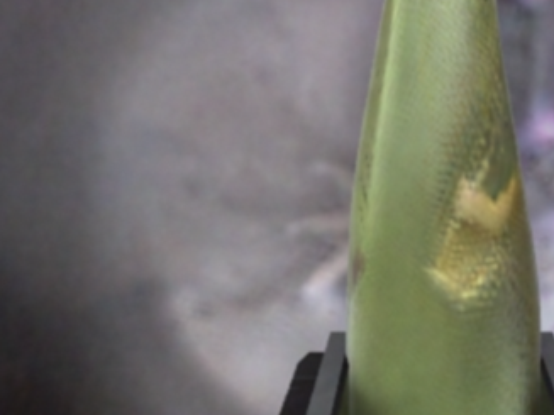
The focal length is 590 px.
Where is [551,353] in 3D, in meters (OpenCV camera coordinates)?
(0.067, 0.035, 0.135)

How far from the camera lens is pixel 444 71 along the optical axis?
0.111 metres

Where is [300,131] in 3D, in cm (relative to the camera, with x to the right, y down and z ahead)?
(0.9, -2.3, 17.5)

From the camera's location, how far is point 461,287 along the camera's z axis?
0.115 metres

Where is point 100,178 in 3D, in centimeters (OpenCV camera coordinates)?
(-4.5, -1.0, 18.0)

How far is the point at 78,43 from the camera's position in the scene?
0.526 ft

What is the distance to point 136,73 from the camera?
17.0 centimetres

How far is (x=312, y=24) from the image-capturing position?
0.165m

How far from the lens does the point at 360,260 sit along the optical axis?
13.1 centimetres

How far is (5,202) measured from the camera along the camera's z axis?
6.80 inches

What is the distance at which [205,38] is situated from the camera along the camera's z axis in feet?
0.550

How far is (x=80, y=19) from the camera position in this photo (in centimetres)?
15.7
